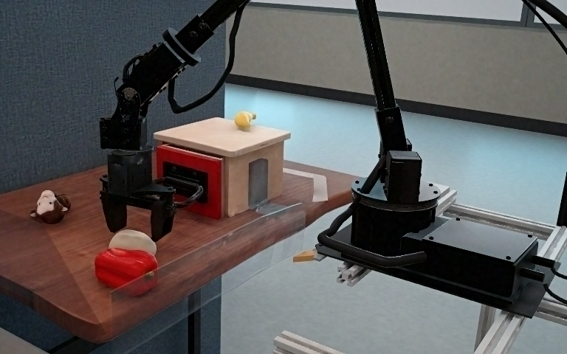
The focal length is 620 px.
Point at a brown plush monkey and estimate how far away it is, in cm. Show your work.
Position in the image: (55, 209)
Edges: (39, 199), (64, 215)
Size in the image = √((64 - 39)² + (215 - 199)²) = 30 px
Real size ≈ 3.9 cm
Distance from the camera = focal length · real size / size in the image = 620 · 3.9 / 30 = 80.6 cm
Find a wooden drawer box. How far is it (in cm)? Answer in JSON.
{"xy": [209, 134], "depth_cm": 92.3}
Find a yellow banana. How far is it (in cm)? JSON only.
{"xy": [241, 119], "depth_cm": 95.1}
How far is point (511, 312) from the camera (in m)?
0.61
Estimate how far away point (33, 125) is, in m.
0.96
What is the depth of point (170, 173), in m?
0.90
